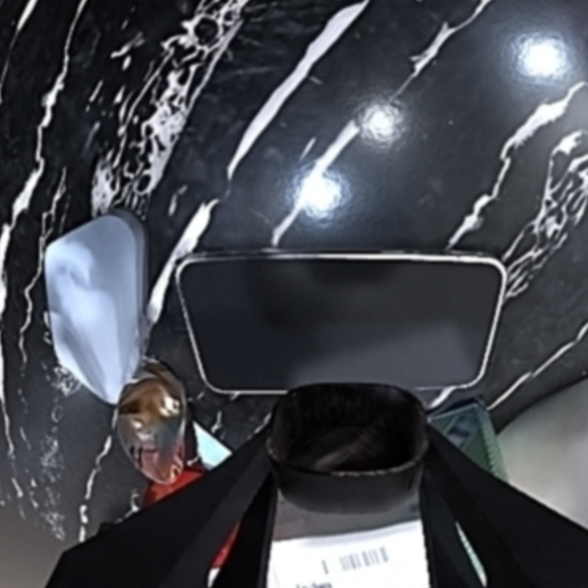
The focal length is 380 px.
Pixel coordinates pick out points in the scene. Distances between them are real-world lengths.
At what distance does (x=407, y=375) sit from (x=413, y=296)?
4.4 cm

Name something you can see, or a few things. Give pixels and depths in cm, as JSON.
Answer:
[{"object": "black smartphone", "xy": [282, 331], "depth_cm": 17.0}, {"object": "dark brown oval ring", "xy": [366, 468], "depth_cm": 10.3}, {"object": "pale blue slab", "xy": [108, 269], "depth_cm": 15.7}]

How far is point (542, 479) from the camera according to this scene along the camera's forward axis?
0.143 m

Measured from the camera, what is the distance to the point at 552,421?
0.162 metres

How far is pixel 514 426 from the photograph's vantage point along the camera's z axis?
183 millimetres

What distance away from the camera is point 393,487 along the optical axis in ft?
0.276

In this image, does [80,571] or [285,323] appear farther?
[285,323]

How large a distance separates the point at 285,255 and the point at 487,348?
102 mm

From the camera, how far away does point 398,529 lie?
0.143m

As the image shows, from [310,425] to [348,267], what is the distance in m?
0.065

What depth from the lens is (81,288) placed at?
0.535ft

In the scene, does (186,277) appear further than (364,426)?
Yes

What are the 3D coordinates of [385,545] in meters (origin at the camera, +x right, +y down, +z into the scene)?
(0.038, 0.111, 0.139)

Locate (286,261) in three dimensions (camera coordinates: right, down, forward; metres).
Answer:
(-0.003, -0.013, 0.153)

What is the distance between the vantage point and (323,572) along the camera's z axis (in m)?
0.140

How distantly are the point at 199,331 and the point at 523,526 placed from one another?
0.510 ft

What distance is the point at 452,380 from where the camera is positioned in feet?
0.564

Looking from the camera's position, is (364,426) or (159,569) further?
(364,426)
